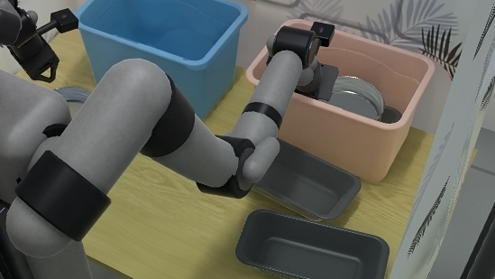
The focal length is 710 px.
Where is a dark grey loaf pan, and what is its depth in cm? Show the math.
Position in the image: (312, 245)
Edges: (239, 235), (385, 271)
Apparent span = √((385 − 239)² + (271 − 235)²) = 150 px
Physical span ≈ 25.7 cm
Distance = focal length × physical span ÷ apparent span = 710 × 25.7 ÷ 150 = 121.6 cm
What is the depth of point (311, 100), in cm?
129.2
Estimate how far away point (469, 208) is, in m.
2.251
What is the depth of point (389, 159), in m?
1.342
